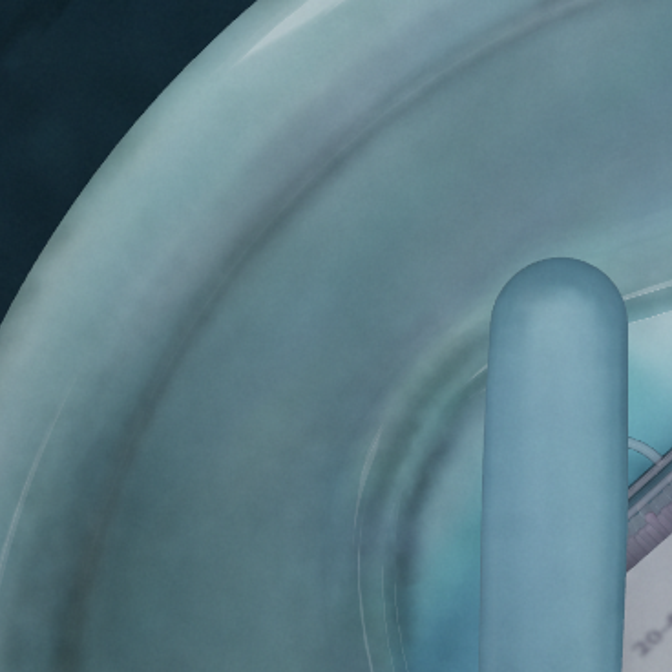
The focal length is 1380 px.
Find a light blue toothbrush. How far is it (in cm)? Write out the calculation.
Location: (572, 577)
Opposite edges: (480, 566), (625, 568)
Span in the image = √((625 - 480)² + (568 - 566)²) = 145 px
True span ≈ 1.6 cm
Depth = focal length × true span / span in the image = 1380 × 1.6 / 145 = 15.2 cm
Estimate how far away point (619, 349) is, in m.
0.146
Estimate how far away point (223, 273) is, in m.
0.184
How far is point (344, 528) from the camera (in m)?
0.265
